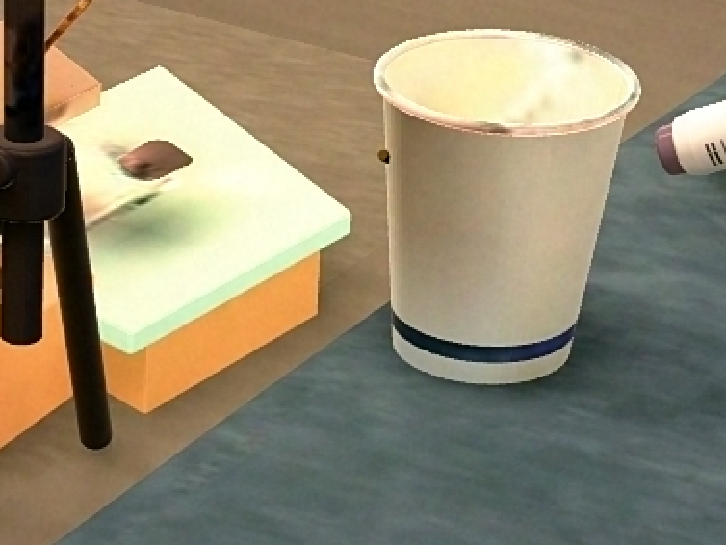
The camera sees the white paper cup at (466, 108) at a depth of 104.3 cm.
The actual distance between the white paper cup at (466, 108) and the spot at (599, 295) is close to 7.5 cm.
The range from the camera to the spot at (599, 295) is 107.3 cm.
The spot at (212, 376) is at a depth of 267.8 cm.
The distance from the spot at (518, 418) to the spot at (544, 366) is 2.8 cm.
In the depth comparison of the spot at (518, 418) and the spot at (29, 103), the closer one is the spot at (518, 418).
